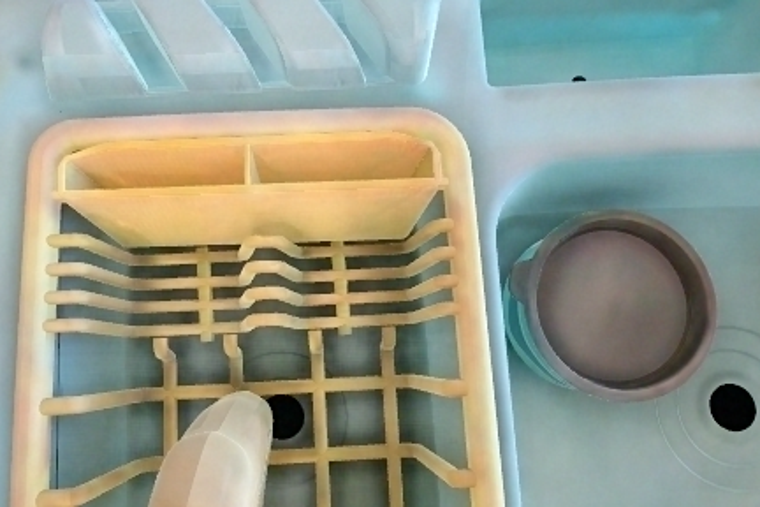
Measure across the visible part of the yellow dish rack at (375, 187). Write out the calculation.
True size ≈ 13.0 cm
Opposite edges: (19, 307), (485, 307)
Apparent size = 485 - 19 = 466 px
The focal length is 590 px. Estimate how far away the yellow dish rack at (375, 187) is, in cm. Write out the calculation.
Distance from the camera = focal length * true size / apparent size = 590 * 13.0 / 466 = 16.5 cm
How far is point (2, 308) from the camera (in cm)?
17.1
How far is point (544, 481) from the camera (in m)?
0.220
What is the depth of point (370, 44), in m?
0.179
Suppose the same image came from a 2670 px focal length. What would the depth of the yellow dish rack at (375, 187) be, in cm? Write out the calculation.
Distance from the camera = focal length * true size / apparent size = 2670 * 13.0 / 466 = 74.5 cm
